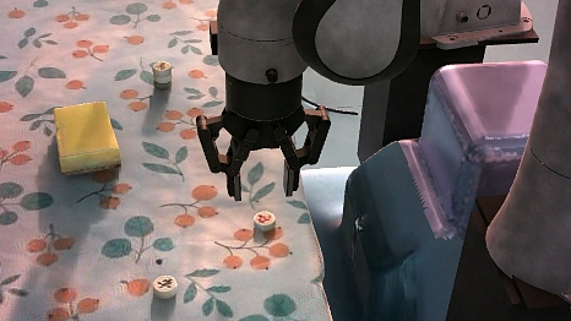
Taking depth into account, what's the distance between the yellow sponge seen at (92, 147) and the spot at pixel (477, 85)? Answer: 50.9cm.
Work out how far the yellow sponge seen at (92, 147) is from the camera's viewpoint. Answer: 100.5cm.
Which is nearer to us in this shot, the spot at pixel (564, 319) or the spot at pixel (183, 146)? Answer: The spot at pixel (564, 319).
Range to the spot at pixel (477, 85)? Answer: 115.2cm.
